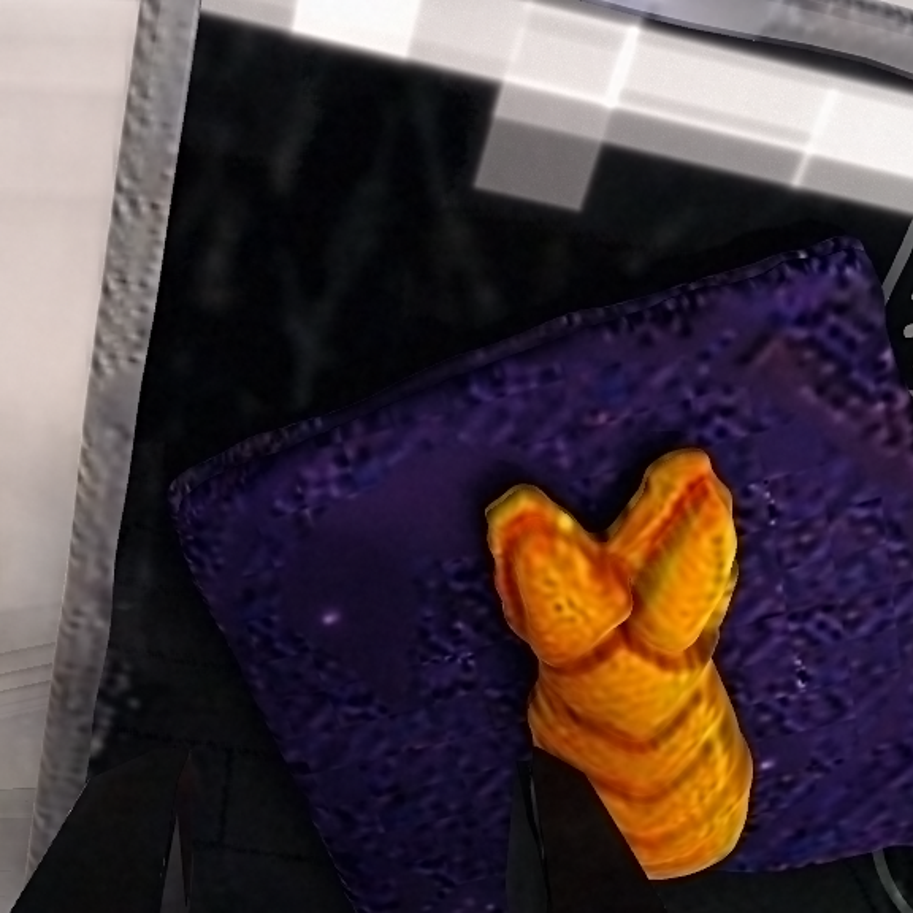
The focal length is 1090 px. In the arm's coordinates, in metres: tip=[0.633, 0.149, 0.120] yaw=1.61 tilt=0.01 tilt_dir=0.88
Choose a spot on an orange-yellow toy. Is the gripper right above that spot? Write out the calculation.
Orange-yellow toy: at (649, 702)
Where the gripper would land: (342, 672)
Offset right in the image ≈ 0.041 m
Offset up in the image ≈ 0.008 m (measured in the arm's xy plane; from this camera angle, the point appears below the landing spot)
Image right, in the arm's axes = (cos(yaw), sin(yaw)) = (cos(1.61), sin(1.61)) = (-0.039, 0.999)
Image up, in the arm's axes = (-sin(yaw), cos(yaw)) = (-0.999, -0.039)
Move = offset right × image right + offset up × image up = 0.041 × (-0.039, 0.999) + 0.008 × (-0.999, -0.039) = (-0.010, 0.041) m
New position = tip + move = (0.633, 0.149) + (-0.010, 0.041) = (0.623, 0.190) m
Distance to move = √((-0.010)² + 0.041²) = 0.042 m
Lined up (within 0.02 m)? 0.042 ≥ 0.02, so no
